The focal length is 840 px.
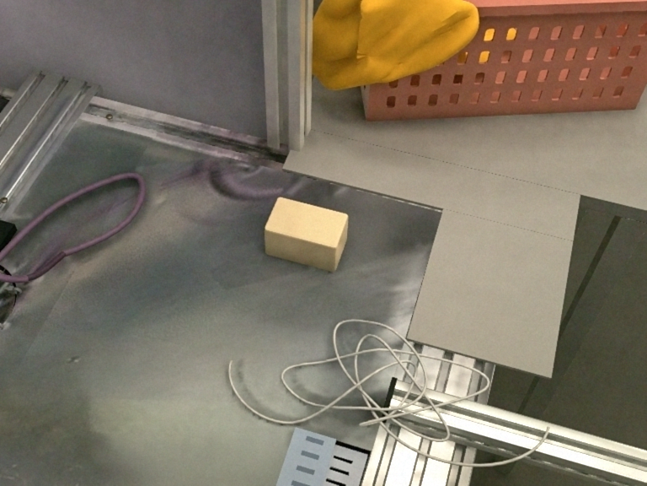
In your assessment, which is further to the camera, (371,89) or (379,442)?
(371,89)

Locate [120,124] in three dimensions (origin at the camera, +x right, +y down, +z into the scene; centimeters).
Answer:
(-23.2, -13.6, 96.7)

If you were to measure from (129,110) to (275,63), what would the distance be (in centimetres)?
22.2

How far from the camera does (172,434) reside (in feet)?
2.440

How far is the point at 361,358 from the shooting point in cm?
79.3

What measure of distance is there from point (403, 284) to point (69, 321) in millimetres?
327

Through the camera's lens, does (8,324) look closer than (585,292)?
Yes

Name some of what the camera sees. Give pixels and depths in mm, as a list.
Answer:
- pale yellow block (302,229): 825 mm

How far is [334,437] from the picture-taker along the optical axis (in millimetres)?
746

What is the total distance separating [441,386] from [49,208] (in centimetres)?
43.3

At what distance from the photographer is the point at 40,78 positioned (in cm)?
101.6

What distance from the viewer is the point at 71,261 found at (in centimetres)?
84.9

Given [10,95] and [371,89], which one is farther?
[10,95]

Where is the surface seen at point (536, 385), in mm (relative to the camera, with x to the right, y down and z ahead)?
(316, 211, 1255)

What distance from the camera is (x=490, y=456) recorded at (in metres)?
1.543

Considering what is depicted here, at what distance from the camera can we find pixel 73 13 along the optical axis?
92.3 cm

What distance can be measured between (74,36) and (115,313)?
0.340m

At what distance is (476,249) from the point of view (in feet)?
2.857
